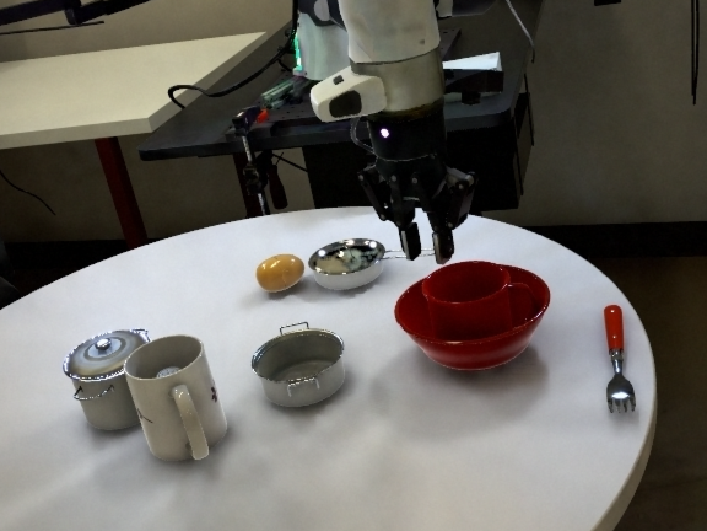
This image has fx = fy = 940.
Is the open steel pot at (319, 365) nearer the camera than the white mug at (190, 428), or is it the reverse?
white mug
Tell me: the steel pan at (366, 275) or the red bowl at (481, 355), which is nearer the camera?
red bowl
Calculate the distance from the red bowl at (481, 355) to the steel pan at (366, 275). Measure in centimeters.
27.7
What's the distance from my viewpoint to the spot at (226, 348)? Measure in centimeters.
111.3
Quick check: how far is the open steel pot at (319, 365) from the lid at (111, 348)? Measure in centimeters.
22.5
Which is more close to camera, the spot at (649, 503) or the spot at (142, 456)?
spot at (142, 456)
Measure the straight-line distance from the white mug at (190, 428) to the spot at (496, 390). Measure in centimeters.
30.2
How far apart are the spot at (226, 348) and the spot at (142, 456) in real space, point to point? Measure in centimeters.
19.9
